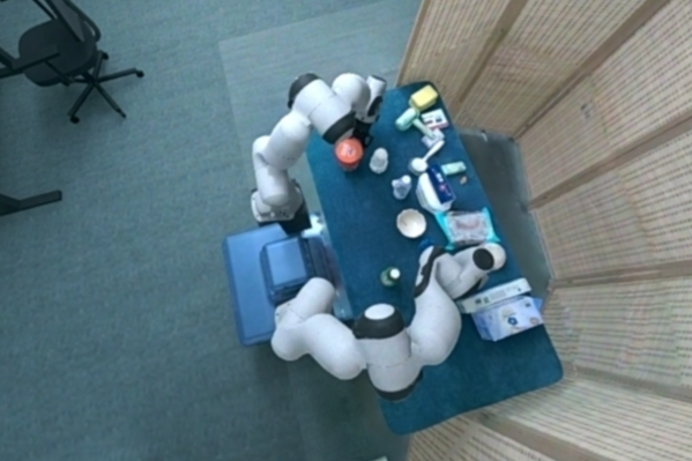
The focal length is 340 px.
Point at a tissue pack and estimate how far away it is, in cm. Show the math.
Location: (520, 315)
Endpoints: (477, 328), (540, 305)
Apparent size = √((540 - 477)² + (328 - 305)²) = 67 px
True size ≈ 24.0 cm
Distance = focal length · true size / apparent size = 340 · 24.0 / 67 = 121.8 cm
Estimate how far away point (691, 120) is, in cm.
118.8
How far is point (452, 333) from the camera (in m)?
0.792
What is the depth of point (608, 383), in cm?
126.1
